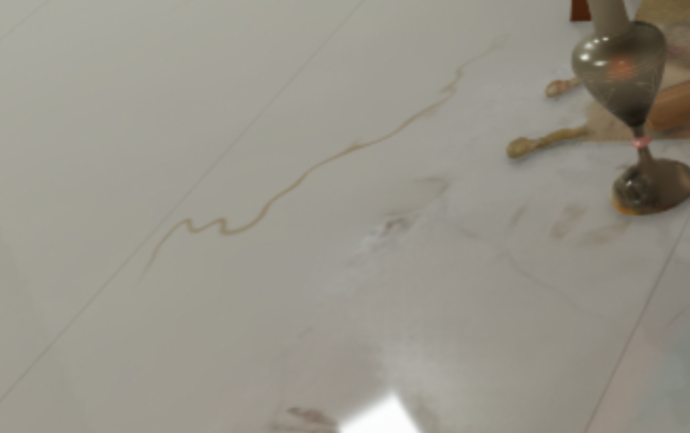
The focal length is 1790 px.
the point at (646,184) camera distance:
162 cm
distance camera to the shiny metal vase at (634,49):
155 cm
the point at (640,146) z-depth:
162 cm
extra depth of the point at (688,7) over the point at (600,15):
43 cm
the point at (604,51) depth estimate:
156 cm
